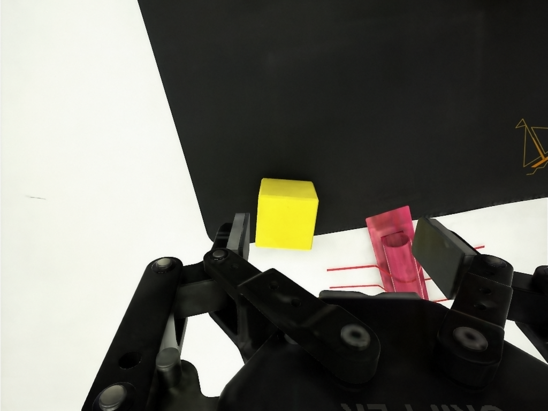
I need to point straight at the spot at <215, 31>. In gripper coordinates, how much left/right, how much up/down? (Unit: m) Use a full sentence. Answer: The in-plane displacement from the gripper axis to the spot at <215, 31> amounts to 0.077 m left and 0.107 m up.
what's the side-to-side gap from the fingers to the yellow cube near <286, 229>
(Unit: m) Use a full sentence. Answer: Lining my fingers up with the yellow cube near <286, 229> takes a sideways move of 0.019 m left.
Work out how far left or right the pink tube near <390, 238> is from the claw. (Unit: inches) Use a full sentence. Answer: The lateral offset of the pink tube near <390, 238> from the gripper fingertips is 3.6 in right.
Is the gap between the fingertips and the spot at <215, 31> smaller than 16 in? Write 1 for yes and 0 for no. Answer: 1
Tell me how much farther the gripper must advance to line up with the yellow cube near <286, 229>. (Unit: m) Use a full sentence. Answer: Along the gripper's pointing direction, the yellow cube near <286, 229> lies ahead of the fingertips by 0.078 m.
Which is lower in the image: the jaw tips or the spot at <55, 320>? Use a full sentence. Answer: In the image, the spot at <55, 320> appears lower than the jaw tips.
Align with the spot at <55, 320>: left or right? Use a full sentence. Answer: The spot at <55, 320> lies to the gripper's left.
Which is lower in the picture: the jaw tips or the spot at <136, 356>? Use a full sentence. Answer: The spot at <136, 356> is lower in the picture.
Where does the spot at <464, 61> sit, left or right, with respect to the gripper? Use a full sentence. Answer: To bring the tool in line with the spot at <464, 61>, nudge it right.
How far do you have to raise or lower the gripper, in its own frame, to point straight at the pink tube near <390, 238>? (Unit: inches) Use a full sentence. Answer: The TCP, moving up or down in the end effector's frame to center on the pink tube near <390, 238>, needs to go 3.2 in down.
